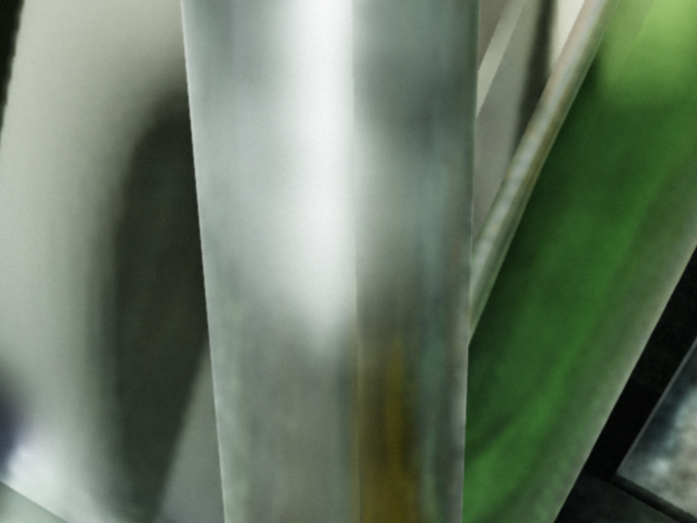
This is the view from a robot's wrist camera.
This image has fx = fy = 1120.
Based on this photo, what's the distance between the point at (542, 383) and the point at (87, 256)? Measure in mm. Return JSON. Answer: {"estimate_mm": 51}
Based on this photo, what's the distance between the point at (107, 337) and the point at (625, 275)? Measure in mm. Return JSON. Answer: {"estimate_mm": 55}
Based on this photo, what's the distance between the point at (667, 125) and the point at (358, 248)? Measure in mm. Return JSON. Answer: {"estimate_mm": 55}
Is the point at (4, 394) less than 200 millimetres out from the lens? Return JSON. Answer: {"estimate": true}
